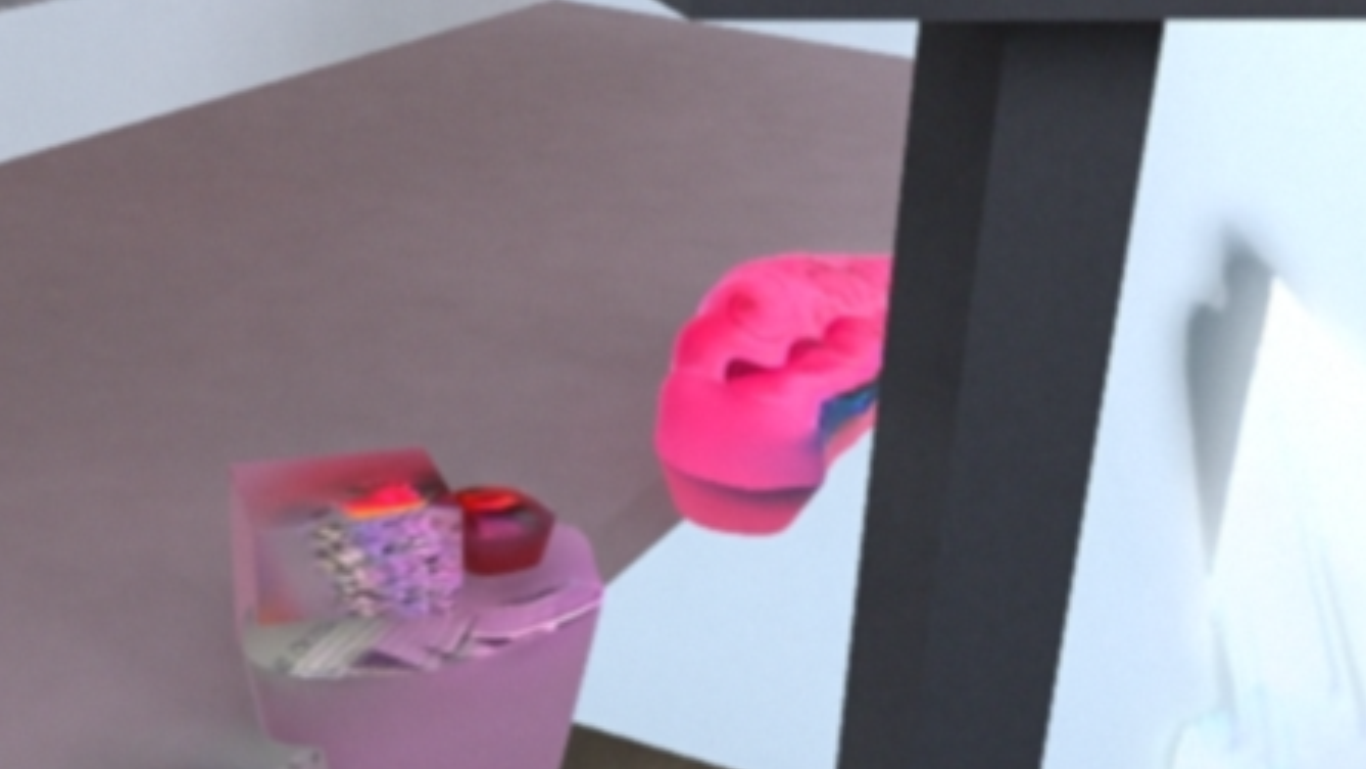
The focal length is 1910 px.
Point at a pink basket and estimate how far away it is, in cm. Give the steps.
Position in the image: (396, 700)
Opposite edges: (238, 647), (599, 616)
Size in the image = √((599 − 238)² + (647 − 616)²) = 362 px
Actual size ≈ 8.8 cm
Depth = focal length × actual size / size in the image = 1910 × 8.8 / 362 = 46.4 cm
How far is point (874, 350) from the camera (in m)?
0.639
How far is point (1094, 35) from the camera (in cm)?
43.8
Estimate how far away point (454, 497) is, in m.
0.475
